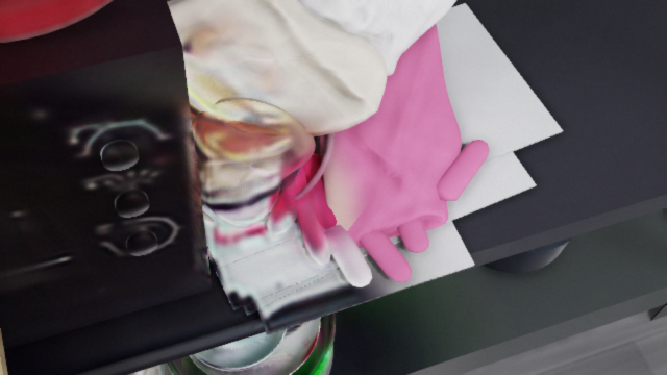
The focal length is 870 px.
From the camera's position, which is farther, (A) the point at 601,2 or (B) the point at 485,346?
(B) the point at 485,346

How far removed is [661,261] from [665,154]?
33.6 centimetres

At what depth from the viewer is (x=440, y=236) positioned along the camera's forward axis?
842 mm

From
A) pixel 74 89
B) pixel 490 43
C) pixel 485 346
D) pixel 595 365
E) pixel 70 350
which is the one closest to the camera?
pixel 74 89

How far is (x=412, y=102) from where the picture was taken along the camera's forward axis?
2.901 ft

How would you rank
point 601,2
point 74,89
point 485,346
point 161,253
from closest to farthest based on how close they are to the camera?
1. point 74,89
2. point 161,253
3. point 601,2
4. point 485,346

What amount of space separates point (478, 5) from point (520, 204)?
0.27 meters

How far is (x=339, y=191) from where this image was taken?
0.83 m

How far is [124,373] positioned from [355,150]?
30.0cm

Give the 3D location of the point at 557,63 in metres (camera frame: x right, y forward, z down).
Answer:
(0.252, 0.978, -0.141)

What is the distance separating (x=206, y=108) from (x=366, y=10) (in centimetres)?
19.3

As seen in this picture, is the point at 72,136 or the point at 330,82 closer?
the point at 72,136

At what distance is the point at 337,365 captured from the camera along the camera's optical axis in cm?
109.5

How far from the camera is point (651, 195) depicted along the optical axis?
889 mm

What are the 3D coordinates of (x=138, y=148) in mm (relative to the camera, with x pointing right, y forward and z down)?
(-132, 586, -26)

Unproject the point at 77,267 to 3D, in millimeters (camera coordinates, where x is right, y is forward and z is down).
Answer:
(-202, 685, 63)

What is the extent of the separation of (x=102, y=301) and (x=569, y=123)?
0.52 metres

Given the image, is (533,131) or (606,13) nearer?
(533,131)

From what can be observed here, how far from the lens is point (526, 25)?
1.01 metres

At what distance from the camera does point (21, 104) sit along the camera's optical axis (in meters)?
0.51

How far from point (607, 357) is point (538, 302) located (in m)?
0.19

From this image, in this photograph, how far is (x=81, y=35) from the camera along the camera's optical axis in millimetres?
517

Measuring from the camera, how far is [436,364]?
1.10 metres
